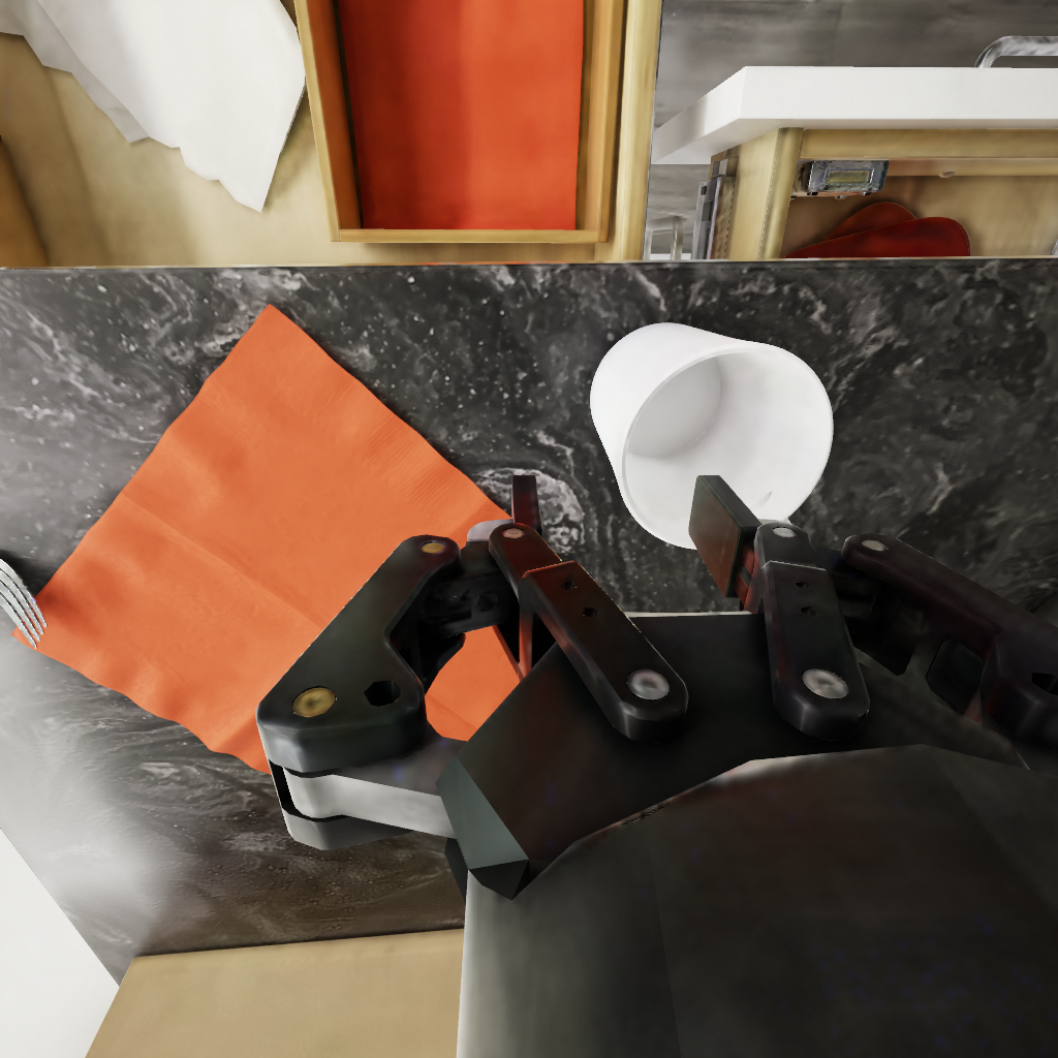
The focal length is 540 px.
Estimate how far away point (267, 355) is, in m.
0.234
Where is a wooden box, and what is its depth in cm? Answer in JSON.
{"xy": [322, 49], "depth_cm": 27.0}
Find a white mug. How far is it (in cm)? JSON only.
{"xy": [666, 390], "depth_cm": 24.7}
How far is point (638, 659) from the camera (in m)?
0.081
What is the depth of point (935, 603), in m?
0.107
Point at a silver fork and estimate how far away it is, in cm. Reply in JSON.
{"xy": [17, 597], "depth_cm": 27.2}
